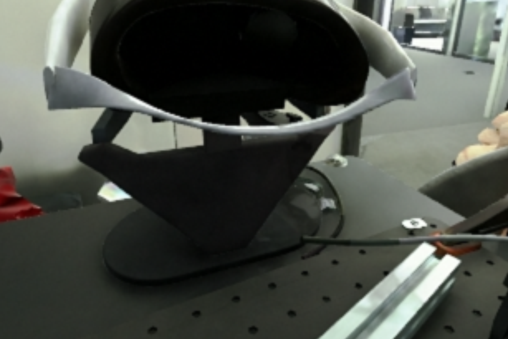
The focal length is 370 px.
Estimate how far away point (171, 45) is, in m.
0.246
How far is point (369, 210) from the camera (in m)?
0.353
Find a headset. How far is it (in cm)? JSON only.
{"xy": [272, 4], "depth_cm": 22.6}
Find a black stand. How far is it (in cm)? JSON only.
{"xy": [254, 190], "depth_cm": 27.7}
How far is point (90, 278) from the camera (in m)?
0.262
